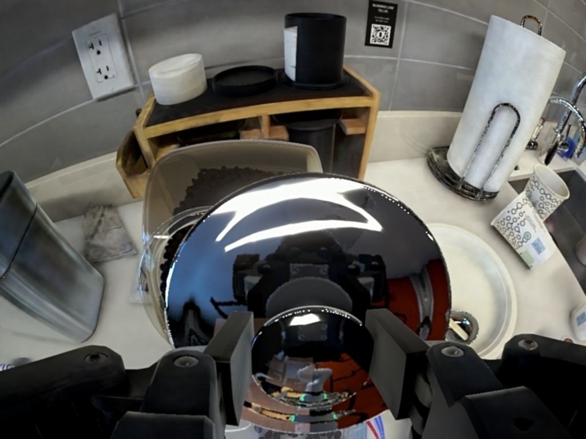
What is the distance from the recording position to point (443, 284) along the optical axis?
9.8 centimetres

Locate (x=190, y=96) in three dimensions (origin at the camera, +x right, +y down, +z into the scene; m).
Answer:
(-0.113, -0.136, 0.260)

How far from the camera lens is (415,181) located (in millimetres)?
464

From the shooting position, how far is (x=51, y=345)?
24.9 cm

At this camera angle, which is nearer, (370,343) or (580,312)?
(370,343)

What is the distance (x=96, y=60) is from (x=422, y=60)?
504 mm

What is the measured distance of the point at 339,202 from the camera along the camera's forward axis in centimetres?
9.7

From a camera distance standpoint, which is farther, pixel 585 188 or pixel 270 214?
pixel 585 188

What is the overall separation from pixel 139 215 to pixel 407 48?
532mm

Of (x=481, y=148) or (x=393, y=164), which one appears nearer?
(x=481, y=148)

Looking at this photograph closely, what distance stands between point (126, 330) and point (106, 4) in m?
0.43

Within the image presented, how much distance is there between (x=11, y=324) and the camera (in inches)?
8.34

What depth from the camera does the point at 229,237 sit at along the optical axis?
0.10 metres

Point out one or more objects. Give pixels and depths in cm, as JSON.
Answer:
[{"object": "wrapper", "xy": [109, 228], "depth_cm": 38.5}, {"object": "black container", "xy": [304, 70], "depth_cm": 25.5}, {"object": "small white round container", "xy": [184, 79], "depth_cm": 24.2}]

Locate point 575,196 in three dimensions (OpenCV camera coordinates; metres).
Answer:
(1.064, -0.087, 0.593)

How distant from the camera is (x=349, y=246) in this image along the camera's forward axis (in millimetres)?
96

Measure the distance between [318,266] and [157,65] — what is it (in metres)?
0.30

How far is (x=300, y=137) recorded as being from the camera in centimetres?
30.2
